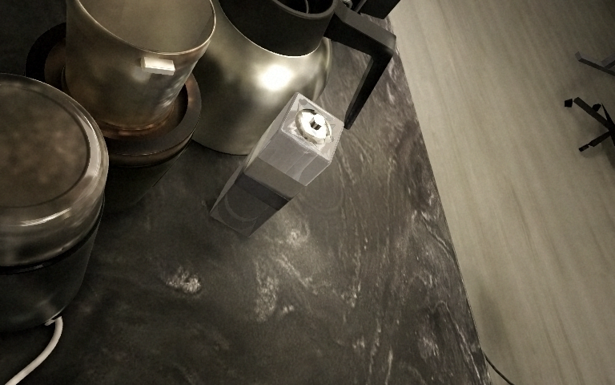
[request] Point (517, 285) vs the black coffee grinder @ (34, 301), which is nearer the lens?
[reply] The black coffee grinder @ (34, 301)
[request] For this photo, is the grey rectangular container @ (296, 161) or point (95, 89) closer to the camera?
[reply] Point (95, 89)
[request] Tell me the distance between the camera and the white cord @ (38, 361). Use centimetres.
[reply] About 30.7cm
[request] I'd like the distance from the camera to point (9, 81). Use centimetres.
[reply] About 20.9cm
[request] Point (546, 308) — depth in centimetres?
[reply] About 200.6cm
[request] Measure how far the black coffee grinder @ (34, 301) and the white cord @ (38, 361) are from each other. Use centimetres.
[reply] About 6.6cm
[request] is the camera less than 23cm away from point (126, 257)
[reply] No
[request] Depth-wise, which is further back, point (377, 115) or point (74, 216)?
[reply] Point (377, 115)
